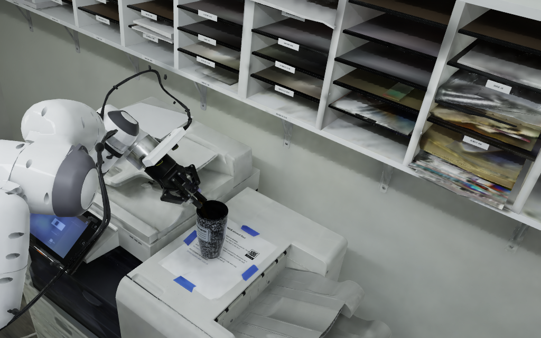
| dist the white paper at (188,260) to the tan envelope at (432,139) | 0.7 m |
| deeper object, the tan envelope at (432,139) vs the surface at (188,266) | the surface at (188,266) |
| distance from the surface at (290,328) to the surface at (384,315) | 0.7 m |
